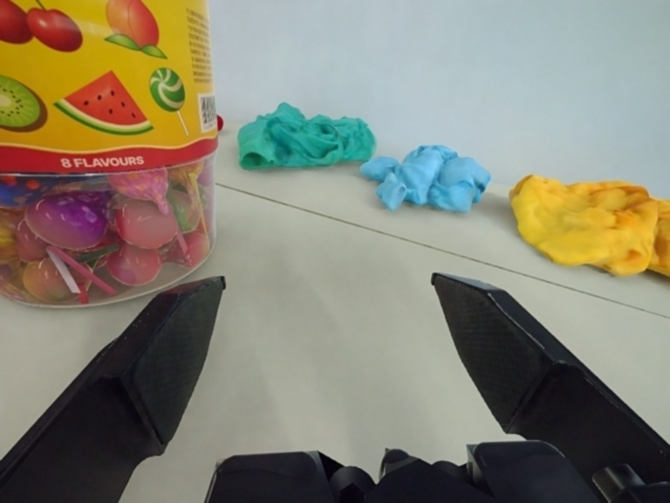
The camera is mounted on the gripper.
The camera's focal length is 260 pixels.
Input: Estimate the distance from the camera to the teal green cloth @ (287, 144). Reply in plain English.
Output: It's 0.417 meters away.
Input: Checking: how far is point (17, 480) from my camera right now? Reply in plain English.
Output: Maybe 0.036 meters.
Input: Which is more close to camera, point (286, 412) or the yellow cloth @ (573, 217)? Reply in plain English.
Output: Point (286, 412) is nearer the lens.
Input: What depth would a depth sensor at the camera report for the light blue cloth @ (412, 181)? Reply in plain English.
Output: About 0.374 meters from the camera.
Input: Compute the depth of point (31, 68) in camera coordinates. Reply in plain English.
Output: Roughly 0.088 meters.
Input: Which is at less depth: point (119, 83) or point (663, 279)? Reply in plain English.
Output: The closer one is point (119, 83).
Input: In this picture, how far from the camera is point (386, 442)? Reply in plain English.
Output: It's roughly 0.117 meters from the lens.
